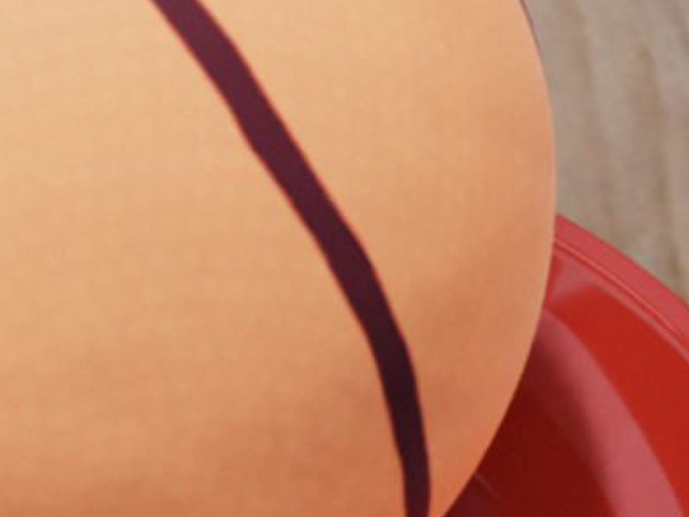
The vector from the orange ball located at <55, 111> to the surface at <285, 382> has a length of 3.0 cm.
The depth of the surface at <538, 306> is 17.3 cm.
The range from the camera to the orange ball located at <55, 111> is 12.9 cm.
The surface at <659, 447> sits 21.9 cm from the camera.
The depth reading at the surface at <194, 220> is 13.2 cm.
